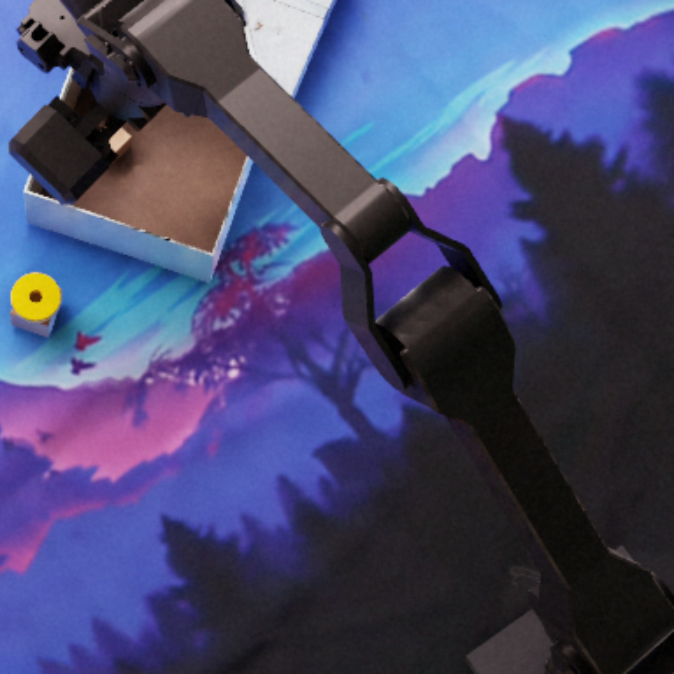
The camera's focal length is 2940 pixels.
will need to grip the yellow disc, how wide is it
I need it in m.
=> I'd put it at 0.04 metres.
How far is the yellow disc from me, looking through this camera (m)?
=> Maybe 2.13 metres.
